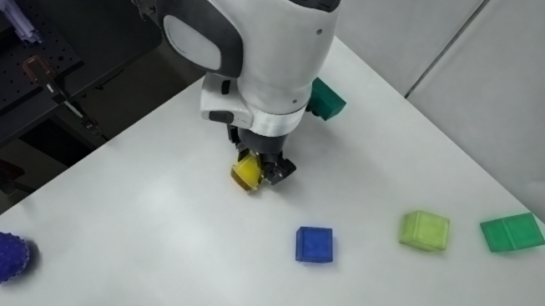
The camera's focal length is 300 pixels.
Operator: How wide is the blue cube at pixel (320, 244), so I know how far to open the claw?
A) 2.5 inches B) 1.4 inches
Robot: A) 2.5 inches
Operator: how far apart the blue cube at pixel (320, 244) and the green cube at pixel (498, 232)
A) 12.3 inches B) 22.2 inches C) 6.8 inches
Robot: A) 12.3 inches
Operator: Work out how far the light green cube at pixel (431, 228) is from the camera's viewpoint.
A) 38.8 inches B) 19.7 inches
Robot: B) 19.7 inches
